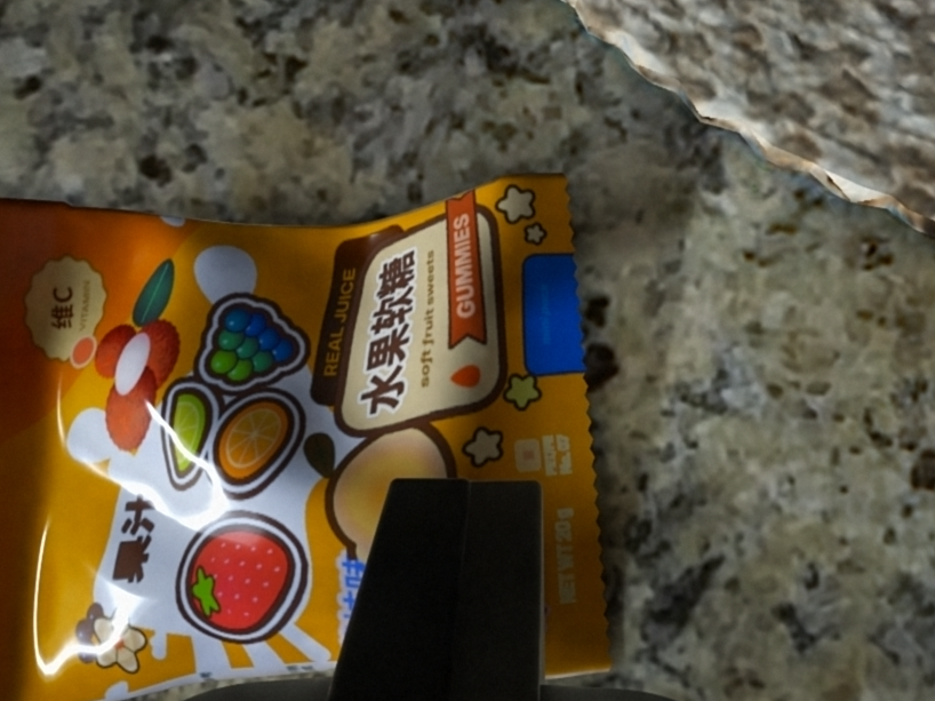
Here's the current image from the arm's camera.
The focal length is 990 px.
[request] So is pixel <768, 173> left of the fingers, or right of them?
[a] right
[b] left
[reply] a
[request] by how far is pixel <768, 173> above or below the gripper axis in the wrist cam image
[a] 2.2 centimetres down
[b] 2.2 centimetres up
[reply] b
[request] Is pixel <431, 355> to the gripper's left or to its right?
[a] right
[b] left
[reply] b
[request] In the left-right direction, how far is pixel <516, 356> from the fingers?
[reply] 0.3 centimetres to the right
